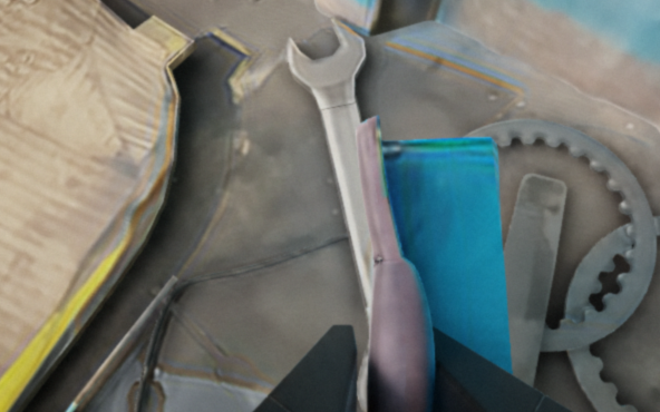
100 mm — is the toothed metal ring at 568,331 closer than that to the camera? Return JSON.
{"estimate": false}

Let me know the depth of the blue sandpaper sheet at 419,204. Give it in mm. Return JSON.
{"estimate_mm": 122}

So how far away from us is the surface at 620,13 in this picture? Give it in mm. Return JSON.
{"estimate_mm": 241}

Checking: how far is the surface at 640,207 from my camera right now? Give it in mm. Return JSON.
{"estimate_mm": 276}

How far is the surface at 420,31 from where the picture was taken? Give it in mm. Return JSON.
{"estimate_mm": 309}

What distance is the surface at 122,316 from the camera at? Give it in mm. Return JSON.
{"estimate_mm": 272}

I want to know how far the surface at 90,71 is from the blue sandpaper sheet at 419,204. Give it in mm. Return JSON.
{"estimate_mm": 217}

